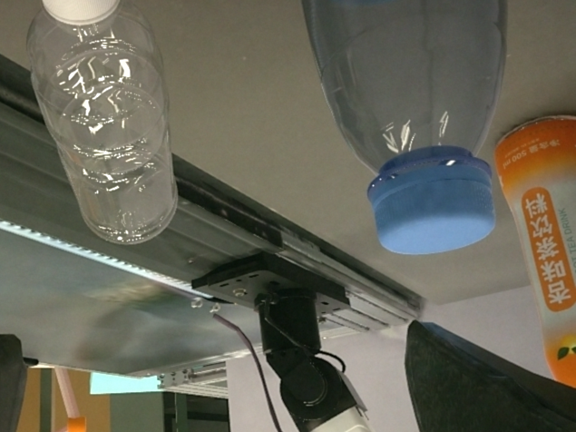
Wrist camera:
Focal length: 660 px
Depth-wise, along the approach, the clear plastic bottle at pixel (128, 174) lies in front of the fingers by 18 cm.
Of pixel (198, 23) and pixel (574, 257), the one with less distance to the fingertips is pixel (198, 23).
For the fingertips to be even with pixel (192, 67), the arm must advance 23 cm.
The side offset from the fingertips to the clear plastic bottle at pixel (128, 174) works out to 4 cm left.
